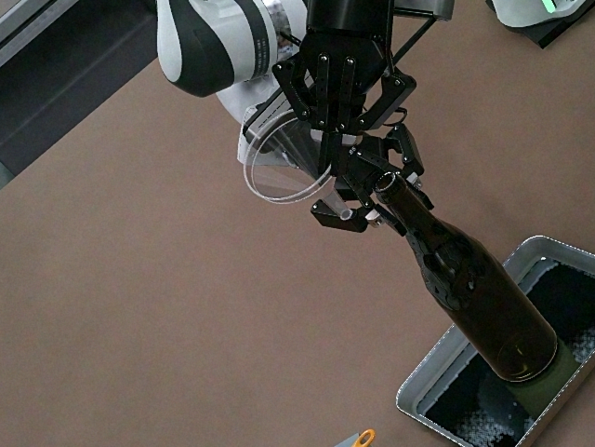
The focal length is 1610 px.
(1) So how far away from us is the point at column 255, row 110 in this picture?
Solution: 1.72 meters
(2) So how far away from us is the dark glass bottle at column 507, row 311 in this picture?
Solution: 1.69 meters
(3) So how far away from us is the point at column 212, row 386 in this picture?
Solution: 2.08 meters
(4) So how far away from us is the point at column 252, row 125 in this picture?
Solution: 1.69 meters
(5) So how far away from us is the point at column 374, row 112 in this picture?
Solution: 1.38 meters
(6) So how far away from us is the point at column 235, row 258 in this picture?
Solution: 2.25 meters
